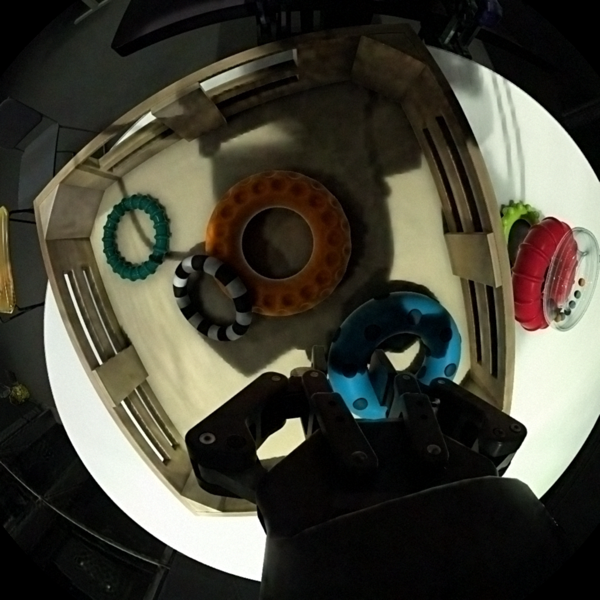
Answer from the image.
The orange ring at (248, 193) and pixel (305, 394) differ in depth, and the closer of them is pixel (305, 394).
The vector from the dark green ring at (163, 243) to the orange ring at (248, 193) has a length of 0.07 metres.
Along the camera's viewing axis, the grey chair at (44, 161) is 0.71 metres out.
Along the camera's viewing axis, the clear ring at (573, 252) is 0.10 metres out.
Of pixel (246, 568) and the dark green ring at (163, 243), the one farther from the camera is pixel (246, 568).
